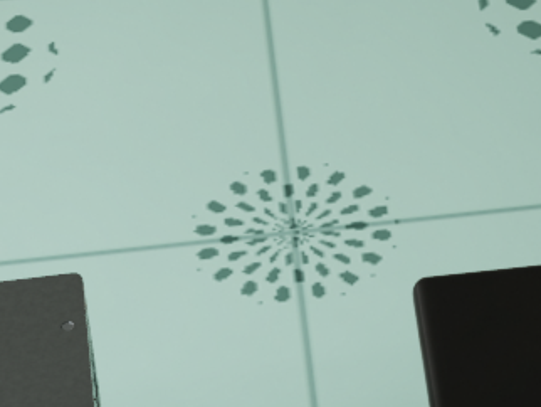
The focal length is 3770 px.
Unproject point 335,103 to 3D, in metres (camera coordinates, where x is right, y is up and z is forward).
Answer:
(0.064, 0.099, 3.724)

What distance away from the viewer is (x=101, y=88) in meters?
3.766

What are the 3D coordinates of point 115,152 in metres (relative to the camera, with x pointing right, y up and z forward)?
(-0.152, 0.050, 3.694)

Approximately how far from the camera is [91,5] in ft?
12.675

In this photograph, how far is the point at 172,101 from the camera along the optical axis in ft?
12.281

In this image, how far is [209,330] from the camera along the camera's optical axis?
11.479ft

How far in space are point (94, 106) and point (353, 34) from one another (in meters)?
0.274

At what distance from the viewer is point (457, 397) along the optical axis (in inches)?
108.87

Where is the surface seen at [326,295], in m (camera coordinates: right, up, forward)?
(0.053, -0.086, 3.522)

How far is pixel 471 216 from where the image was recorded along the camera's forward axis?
3.589m

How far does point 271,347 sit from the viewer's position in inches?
136.87

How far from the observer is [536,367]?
2.783 m

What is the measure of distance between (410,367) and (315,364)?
8.8cm

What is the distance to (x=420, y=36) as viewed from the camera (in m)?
3.791
